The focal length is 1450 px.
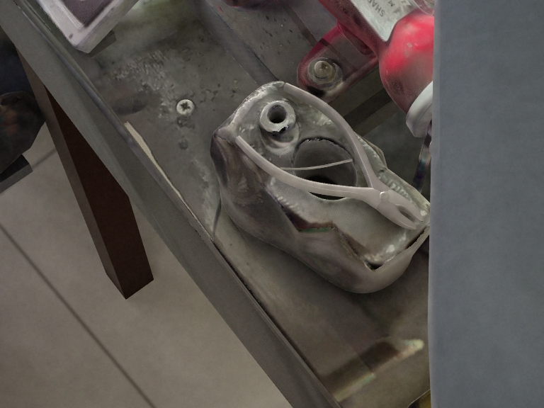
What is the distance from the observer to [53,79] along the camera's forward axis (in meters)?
0.886

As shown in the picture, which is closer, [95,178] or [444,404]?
[444,404]

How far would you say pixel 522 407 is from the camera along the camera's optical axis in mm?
246

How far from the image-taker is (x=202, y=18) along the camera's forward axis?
797 mm

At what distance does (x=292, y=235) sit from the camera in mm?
720

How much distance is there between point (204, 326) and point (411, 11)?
966mm

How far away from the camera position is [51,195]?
67.36 inches

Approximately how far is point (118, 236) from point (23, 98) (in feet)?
0.902

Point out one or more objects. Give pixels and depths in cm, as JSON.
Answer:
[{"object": "metal nippers", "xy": [391, 211], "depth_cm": 68.9}]

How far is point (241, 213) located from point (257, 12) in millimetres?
113

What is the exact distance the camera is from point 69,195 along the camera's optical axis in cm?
171.0

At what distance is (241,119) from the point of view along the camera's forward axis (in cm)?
71.9

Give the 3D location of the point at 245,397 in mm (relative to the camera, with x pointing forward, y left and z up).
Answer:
(1613, 30, -215)

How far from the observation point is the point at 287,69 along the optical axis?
29.84 inches

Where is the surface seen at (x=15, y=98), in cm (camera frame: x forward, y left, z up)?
(124.3, 21.9, 9.1)

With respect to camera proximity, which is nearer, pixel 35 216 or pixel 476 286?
pixel 476 286

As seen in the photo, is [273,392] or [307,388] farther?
[273,392]

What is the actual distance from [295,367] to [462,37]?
0.495m
